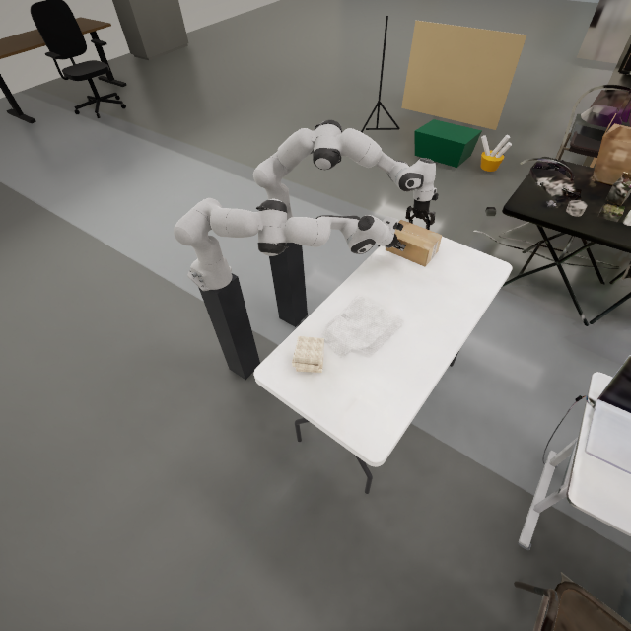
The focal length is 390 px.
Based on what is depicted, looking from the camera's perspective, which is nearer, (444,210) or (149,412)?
(149,412)

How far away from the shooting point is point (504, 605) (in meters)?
1.642

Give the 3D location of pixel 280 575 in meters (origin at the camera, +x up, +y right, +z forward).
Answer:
(-1.157, -0.156, 1.741)

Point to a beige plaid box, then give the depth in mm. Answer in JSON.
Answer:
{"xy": [308, 354], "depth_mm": 1461}

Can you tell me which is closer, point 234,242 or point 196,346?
point 196,346

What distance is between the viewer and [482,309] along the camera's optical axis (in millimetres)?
1696

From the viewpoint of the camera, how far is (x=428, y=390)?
144.9 centimetres

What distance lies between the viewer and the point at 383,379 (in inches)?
58.61

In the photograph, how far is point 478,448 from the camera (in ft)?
6.816

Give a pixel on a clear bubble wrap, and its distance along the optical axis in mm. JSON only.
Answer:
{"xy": [345, 332], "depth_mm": 1629}

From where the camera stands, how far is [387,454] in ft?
4.277

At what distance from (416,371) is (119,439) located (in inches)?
66.87

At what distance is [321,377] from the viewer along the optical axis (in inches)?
59.23

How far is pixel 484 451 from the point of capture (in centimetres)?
206.6

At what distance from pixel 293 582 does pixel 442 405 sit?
3.859ft

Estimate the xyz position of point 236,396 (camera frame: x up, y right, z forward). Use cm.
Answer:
(-48.5, -47.3, 233.0)

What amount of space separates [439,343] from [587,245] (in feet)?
4.248

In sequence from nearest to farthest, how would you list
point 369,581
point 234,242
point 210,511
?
point 369,581 < point 210,511 < point 234,242

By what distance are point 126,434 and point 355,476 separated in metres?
1.293
